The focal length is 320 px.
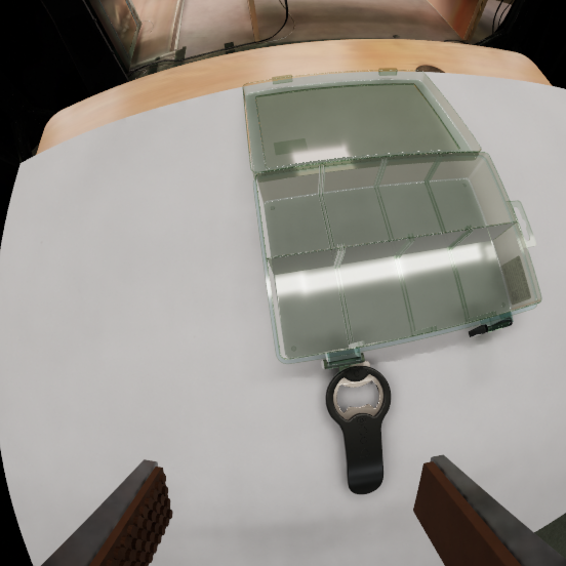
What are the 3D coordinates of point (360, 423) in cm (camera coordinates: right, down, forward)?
(5.2, 9.6, 19.7)

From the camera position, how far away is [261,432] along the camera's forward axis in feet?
0.69

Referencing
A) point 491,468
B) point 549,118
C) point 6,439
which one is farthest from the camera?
point 549,118

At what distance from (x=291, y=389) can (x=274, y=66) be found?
1.179ft

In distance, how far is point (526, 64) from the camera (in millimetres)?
325

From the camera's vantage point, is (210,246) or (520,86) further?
(520,86)

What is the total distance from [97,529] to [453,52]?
0.56 metres

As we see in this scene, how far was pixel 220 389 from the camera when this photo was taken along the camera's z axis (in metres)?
0.22

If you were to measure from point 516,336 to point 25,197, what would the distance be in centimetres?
52.6

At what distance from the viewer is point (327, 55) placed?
330mm

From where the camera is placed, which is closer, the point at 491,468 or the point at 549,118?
the point at 491,468

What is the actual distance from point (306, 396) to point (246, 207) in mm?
154

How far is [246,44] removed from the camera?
1.24 meters

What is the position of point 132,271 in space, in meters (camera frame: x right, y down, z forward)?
(-0.126, -0.009, 0.247)

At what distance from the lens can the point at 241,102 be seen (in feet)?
0.94

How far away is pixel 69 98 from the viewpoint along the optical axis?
38.59 inches

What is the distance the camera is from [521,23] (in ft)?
2.29
